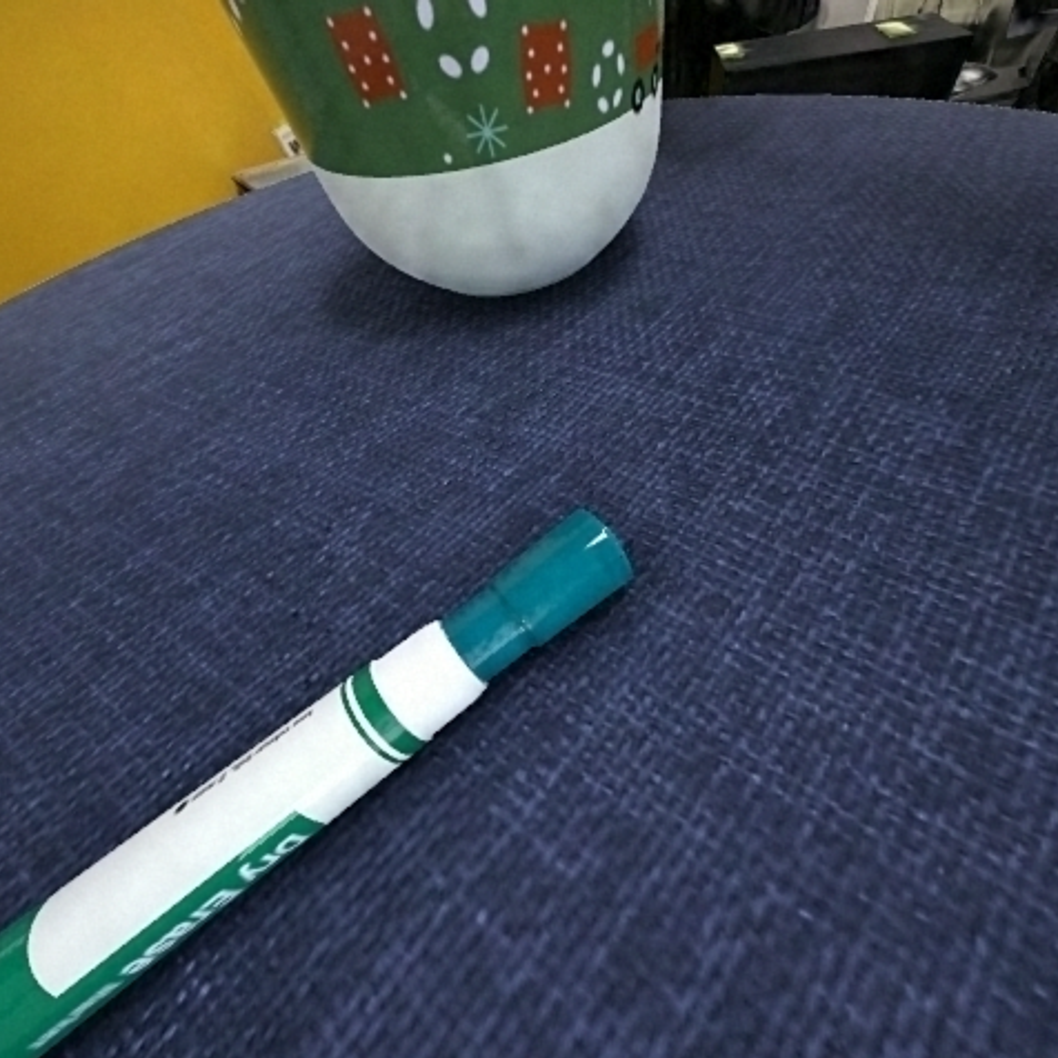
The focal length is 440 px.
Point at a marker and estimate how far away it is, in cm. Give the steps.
Location: (343, 747)
Edges: (147, 824), (213, 915)
Apparent span = √((213 − 147)² + (915 − 824)²) = 112 px
True span ≈ 1.7 cm
Distance = focal length × true span / apparent span = 440 × 1.7 / 112 = 6.7 cm
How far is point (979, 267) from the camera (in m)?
0.138
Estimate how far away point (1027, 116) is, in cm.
18.8
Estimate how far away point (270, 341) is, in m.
0.166
